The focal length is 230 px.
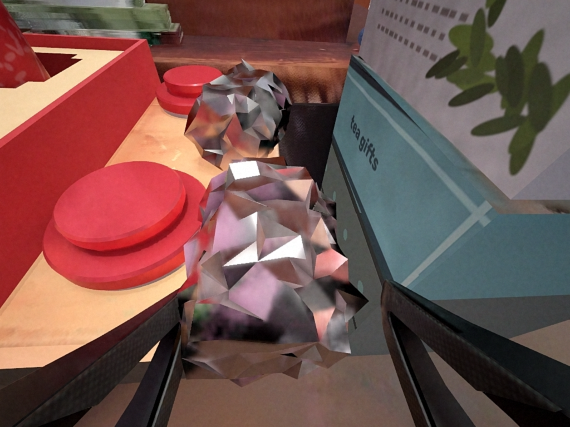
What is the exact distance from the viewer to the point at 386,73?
0.265 metres

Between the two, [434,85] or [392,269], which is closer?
[434,85]

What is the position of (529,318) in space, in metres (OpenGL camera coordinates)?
(0.359, -0.155, -0.336)

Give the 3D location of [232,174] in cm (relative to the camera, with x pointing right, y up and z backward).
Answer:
(-2.4, 1.8, -10.5)

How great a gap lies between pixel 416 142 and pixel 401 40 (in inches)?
4.81

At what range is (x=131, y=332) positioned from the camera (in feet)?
0.208

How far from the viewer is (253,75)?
0.191 meters

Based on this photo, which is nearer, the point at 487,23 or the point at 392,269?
the point at 487,23

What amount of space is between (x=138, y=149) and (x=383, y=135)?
25.7 centimetres

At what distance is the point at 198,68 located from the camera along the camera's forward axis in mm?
287

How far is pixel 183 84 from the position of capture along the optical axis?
25.1 cm

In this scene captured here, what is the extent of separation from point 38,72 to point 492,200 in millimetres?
412

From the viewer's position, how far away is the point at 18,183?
5.11 inches

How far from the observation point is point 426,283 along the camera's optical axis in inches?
7.94

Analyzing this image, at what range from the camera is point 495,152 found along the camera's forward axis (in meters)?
0.148

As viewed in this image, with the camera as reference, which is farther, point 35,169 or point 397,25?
point 397,25

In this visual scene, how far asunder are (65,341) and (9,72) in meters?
0.260
